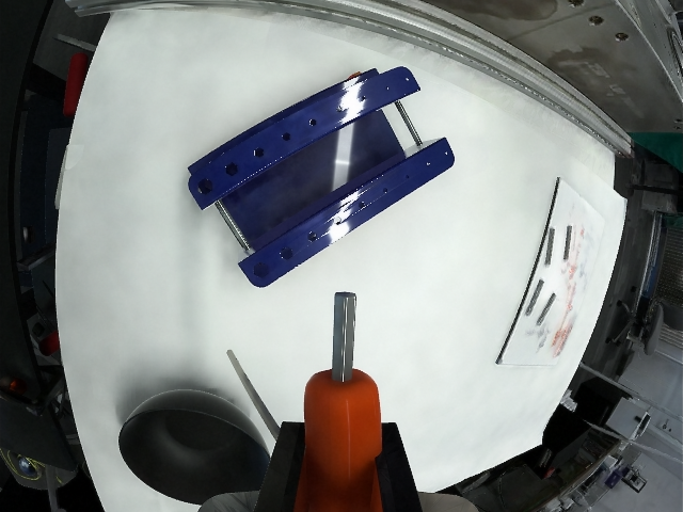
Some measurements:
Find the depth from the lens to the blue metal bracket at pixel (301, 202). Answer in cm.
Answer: ~28.7 centimeters
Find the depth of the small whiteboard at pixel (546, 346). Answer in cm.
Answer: ~44.8 centimeters
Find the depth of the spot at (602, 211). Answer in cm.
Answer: ~44.1 centimeters
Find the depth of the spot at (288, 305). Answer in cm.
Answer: ~30.7 centimeters
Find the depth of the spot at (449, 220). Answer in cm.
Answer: ~34.0 centimeters
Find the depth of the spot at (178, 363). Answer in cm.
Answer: ~28.6 centimeters
